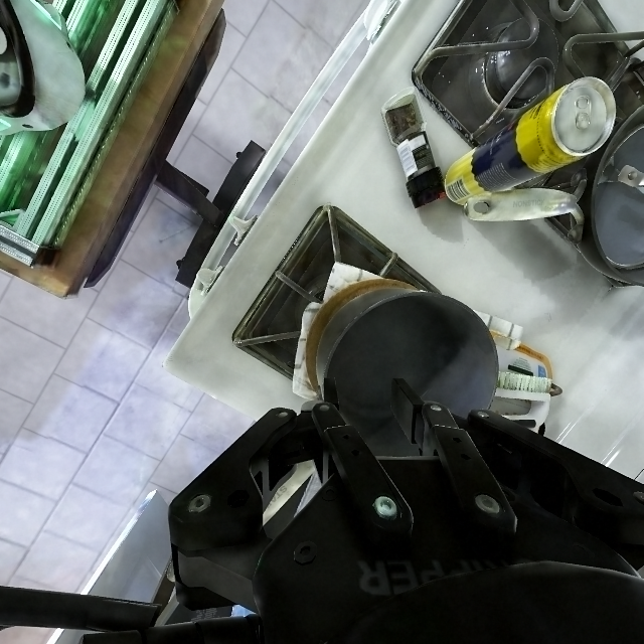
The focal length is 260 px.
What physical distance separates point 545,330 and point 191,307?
1.864 ft

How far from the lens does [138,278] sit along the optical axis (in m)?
1.139

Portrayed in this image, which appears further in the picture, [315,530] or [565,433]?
[565,433]

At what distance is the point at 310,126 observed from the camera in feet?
3.668

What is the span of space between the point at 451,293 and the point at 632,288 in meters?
0.296

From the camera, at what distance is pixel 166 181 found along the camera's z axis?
56.5cm

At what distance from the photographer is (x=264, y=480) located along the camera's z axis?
9.2 centimetres

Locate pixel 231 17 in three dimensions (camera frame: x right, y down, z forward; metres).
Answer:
(-0.357, -1.207, 1.018)

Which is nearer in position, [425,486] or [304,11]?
[425,486]

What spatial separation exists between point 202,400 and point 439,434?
1.380 meters

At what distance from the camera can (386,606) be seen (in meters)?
0.034

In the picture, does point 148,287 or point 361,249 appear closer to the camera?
point 361,249

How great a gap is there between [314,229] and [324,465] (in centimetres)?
28.3

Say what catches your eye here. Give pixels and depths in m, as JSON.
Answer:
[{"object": "long white bar", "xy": [351, 42], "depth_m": 0.407}, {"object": "checked cloth", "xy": [344, 277], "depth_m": 0.304}, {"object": "tall yellow can", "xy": [572, 126], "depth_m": 0.198}, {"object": "grey frying pan", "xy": [504, 209], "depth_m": 0.230}, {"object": "jar", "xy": [419, 164], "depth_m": 0.293}, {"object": "grate", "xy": [508, 45], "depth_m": 0.281}]

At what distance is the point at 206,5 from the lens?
41.3cm

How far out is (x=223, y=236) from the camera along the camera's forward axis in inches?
17.00

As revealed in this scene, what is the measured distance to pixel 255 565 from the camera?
0.061 meters

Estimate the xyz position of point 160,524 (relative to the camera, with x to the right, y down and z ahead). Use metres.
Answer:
(-0.778, 0.977, 1.237)
